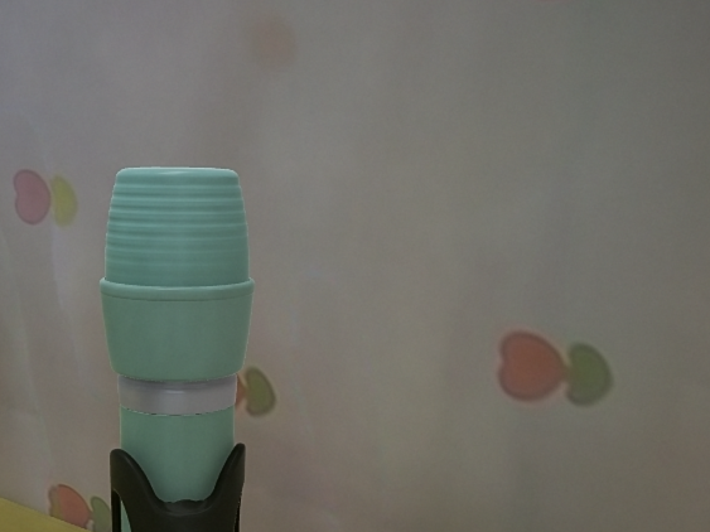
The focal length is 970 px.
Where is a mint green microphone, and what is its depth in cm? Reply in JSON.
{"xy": [173, 380], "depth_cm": 27.3}
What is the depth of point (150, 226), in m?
0.267
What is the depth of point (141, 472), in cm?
27.9
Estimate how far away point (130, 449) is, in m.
0.284
